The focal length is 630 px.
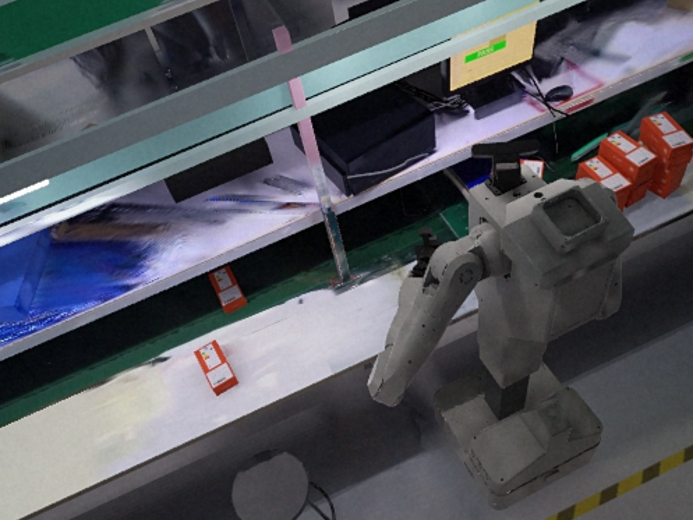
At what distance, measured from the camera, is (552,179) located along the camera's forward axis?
271.7cm

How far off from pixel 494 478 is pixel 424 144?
1264 mm

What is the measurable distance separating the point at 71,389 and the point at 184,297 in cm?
56.1

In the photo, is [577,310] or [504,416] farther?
[504,416]

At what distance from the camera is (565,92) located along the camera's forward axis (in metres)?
2.341

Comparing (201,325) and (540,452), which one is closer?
(540,452)

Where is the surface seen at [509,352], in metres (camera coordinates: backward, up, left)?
(-2.114, -0.303, -0.538)

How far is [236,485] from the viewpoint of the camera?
7.845 ft

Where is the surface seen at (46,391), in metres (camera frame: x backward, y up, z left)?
(-2.447, -0.517, 1.181)

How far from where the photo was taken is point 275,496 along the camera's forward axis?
2346 millimetres

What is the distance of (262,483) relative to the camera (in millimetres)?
2384

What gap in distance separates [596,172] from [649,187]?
0.763 ft

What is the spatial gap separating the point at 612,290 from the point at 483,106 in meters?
0.858

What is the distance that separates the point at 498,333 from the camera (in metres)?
2.058

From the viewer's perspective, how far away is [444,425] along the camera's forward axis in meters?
2.746

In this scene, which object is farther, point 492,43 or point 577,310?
point 492,43

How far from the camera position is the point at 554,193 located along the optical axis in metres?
1.594

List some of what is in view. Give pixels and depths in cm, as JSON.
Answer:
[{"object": "orange box", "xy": [229, 299], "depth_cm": 251.5}, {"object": "round dark stool", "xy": [258, 502], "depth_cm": 234.2}]
